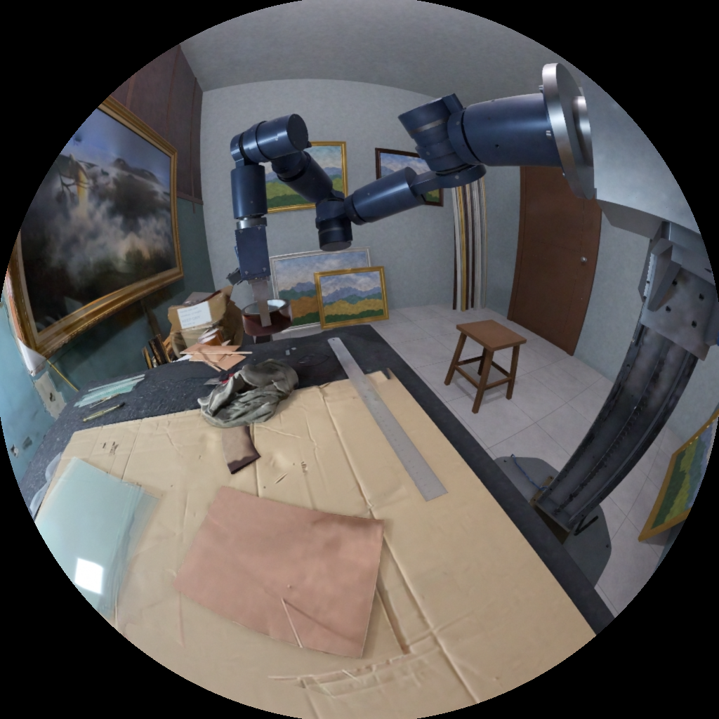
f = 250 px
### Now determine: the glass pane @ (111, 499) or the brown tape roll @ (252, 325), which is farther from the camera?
Looks like the brown tape roll.

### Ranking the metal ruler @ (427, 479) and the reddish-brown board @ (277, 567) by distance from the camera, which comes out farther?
The more distant is the metal ruler.

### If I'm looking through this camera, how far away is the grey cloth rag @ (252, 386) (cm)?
Approximately 39.0 cm.

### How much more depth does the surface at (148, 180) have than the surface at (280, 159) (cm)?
The surface at (148, 180) is farther by 45.1 cm.

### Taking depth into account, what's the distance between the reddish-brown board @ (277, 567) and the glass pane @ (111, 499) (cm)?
About 25.9 cm, straight-line.

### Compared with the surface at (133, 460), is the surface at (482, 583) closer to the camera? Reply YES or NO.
YES

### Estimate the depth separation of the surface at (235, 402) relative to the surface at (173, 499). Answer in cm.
14.8 cm behind.

